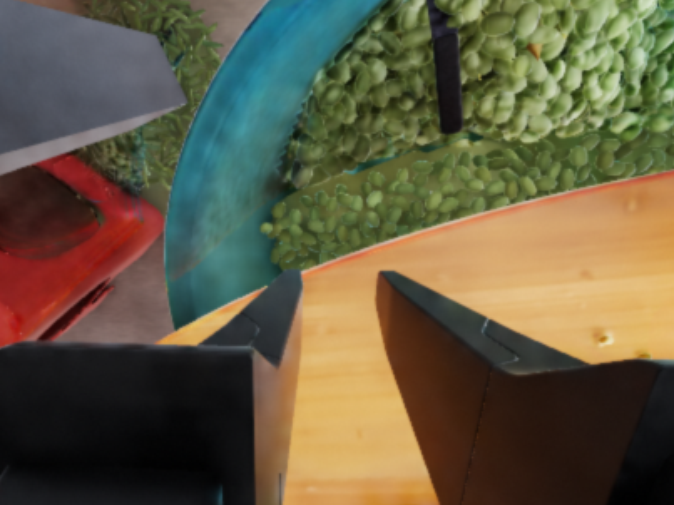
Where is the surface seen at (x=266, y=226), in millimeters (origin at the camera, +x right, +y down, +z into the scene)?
(-65, -23, 311)

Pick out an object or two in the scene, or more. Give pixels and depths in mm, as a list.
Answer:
- small dark flat bar (444, 37): 240 mm
- shelled green beans (562, 132): 306 mm

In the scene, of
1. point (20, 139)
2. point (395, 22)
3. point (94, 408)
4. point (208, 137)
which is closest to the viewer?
point (94, 408)

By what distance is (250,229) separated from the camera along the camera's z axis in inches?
11.68

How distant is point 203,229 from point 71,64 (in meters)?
0.340

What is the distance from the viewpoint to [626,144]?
0.318 m

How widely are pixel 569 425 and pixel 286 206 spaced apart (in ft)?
0.962

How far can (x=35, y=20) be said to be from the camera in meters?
0.346

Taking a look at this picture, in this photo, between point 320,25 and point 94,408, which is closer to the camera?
point 94,408

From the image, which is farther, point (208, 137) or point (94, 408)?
point (208, 137)

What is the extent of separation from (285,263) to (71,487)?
30.8 centimetres

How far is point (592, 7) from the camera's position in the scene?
0.777 ft

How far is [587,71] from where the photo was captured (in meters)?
0.277

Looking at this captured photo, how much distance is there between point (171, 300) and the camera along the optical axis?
0.230m

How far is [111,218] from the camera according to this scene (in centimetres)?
74.3

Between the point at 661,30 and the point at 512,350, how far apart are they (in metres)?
0.309

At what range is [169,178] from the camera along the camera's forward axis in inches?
33.26

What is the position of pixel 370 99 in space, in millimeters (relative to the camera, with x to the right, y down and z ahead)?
(13, -108, 283)
